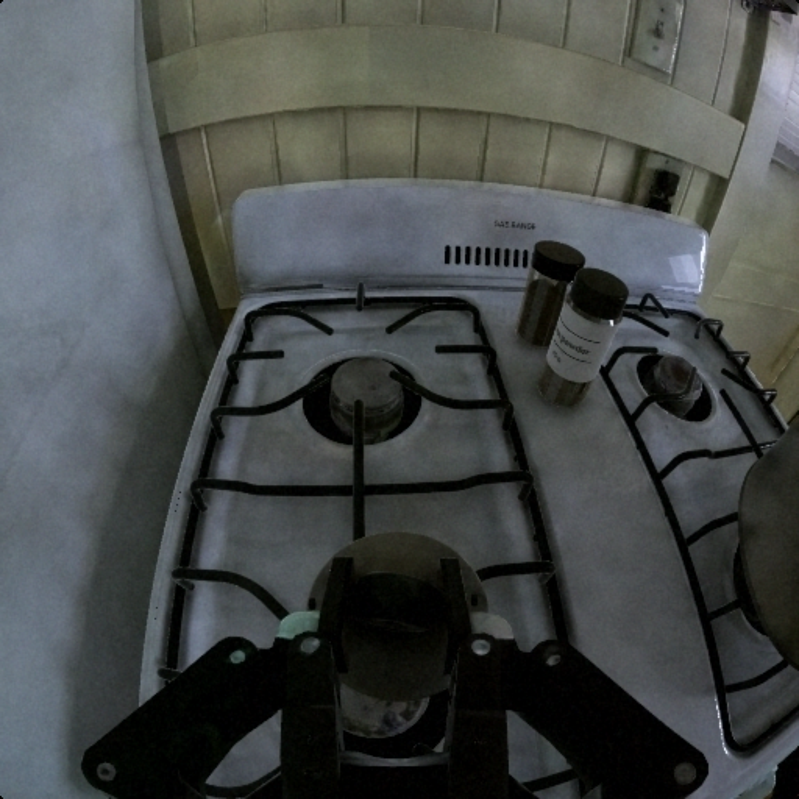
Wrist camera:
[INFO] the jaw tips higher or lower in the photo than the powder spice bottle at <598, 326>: lower
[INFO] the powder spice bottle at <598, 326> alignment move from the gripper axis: right 13.2 cm, then up 8.2 cm
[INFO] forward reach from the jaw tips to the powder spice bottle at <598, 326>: 12.5 cm
